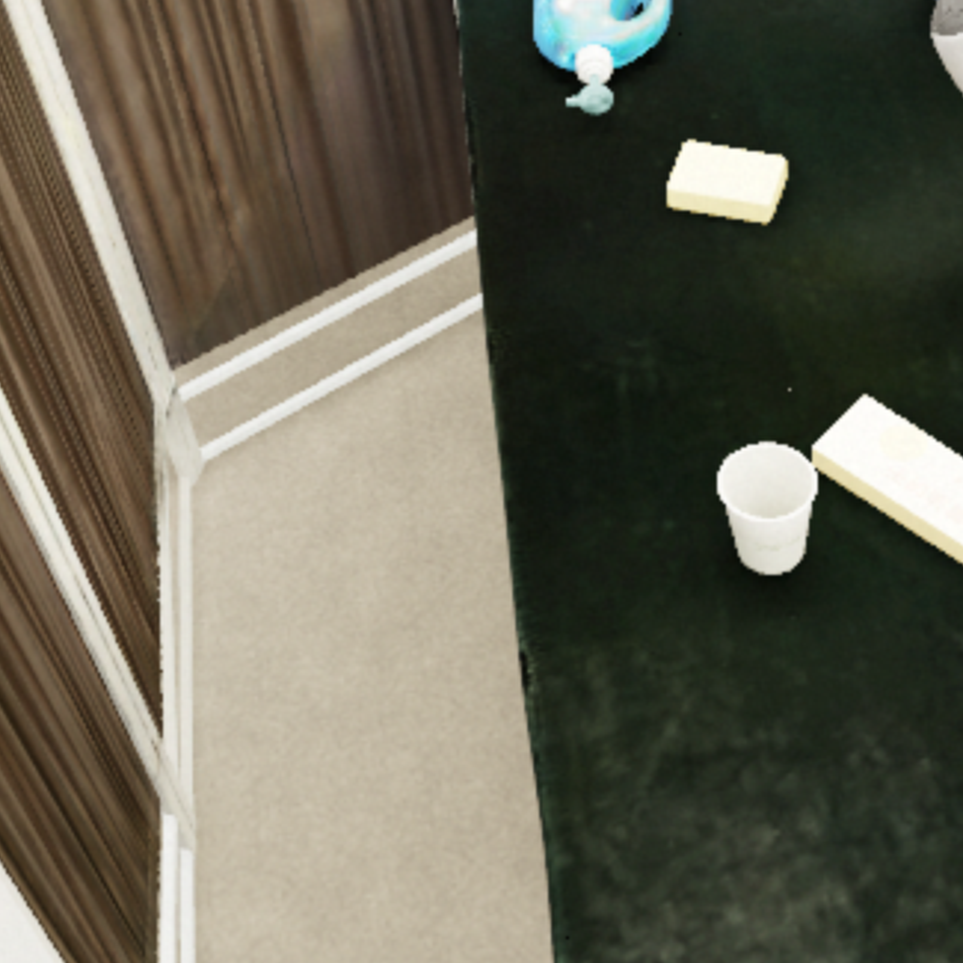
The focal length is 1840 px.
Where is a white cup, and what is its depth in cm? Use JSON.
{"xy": [768, 537], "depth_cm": 137.3}
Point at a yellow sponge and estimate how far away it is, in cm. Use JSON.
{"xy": [730, 194], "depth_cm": 168.5}
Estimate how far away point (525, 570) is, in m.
1.444
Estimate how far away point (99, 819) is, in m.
1.726
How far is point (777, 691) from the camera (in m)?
1.348
